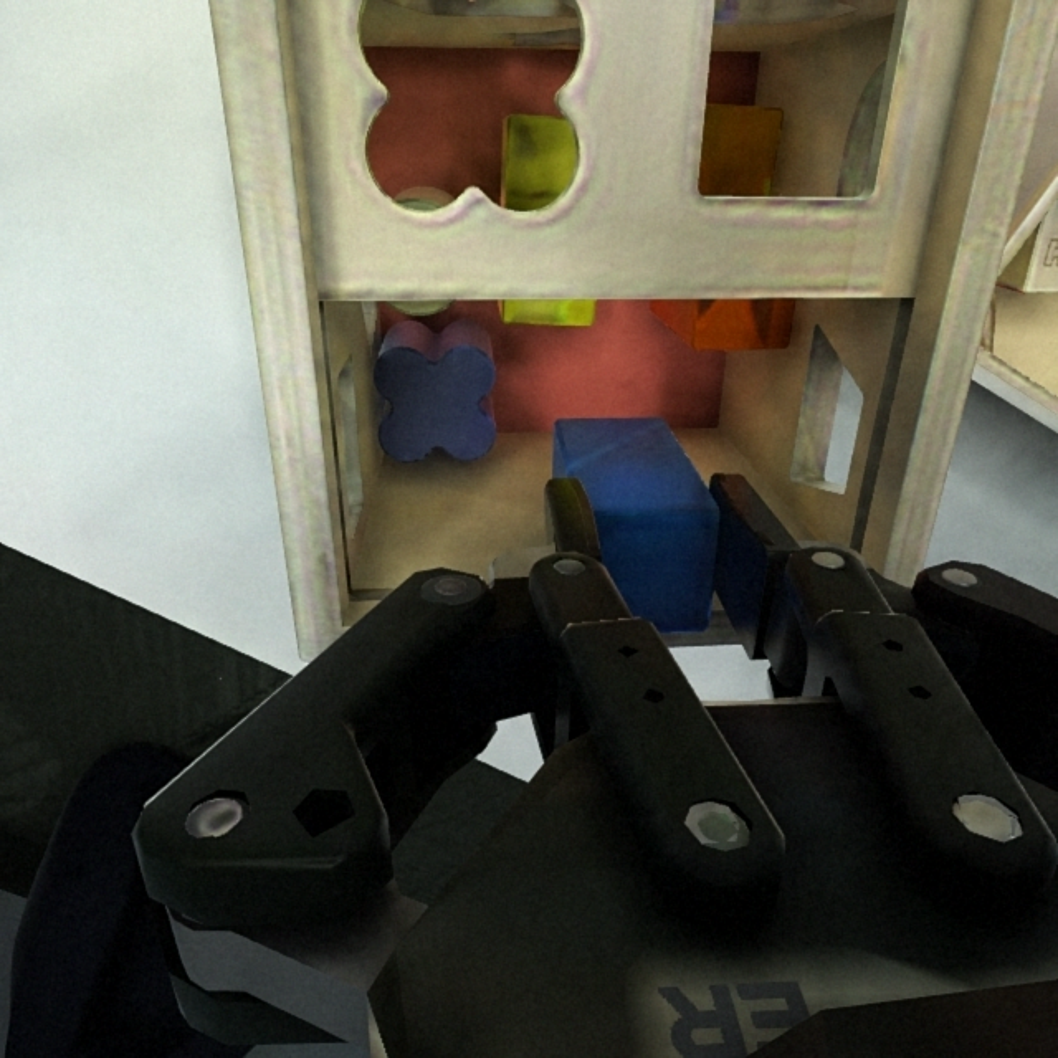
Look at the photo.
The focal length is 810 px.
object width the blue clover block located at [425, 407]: 3.3 centimetres.
